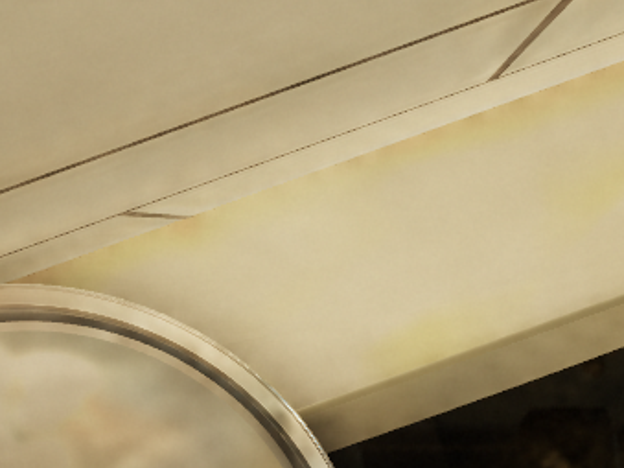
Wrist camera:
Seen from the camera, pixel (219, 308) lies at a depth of 140 millimetres.
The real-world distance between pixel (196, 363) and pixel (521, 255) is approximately 57 millimetres.
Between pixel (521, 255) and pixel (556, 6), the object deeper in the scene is pixel (521, 255).
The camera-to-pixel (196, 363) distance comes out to 116 millimetres.
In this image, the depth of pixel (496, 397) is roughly 133 millimetres.
